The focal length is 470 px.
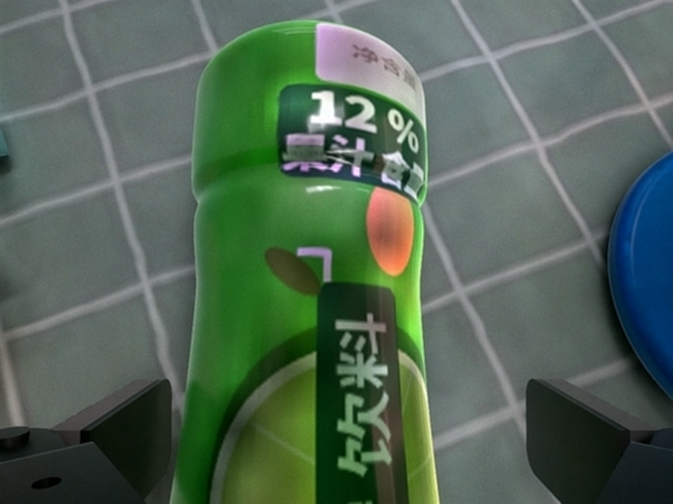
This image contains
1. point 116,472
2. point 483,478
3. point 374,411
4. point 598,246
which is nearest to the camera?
point 116,472

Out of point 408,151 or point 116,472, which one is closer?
point 116,472

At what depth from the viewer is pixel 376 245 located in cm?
10.1

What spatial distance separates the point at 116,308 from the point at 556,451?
13.0 centimetres

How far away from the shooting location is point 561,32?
184 mm

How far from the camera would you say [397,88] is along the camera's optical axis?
0.366 ft

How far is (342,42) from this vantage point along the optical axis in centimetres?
10.7

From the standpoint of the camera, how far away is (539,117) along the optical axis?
172 millimetres

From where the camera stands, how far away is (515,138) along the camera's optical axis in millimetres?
169

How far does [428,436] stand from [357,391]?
0.024 metres

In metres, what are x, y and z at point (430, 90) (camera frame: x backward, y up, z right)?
(-0.173, 0.060, 0.035)

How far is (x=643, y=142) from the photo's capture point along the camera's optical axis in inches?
6.75

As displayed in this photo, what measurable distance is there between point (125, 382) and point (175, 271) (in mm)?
37

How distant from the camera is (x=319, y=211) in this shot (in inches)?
3.83

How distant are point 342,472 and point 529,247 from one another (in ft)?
0.353

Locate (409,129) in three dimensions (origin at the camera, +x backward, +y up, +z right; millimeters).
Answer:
(-112, 29, 17)

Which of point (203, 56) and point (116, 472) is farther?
point (203, 56)
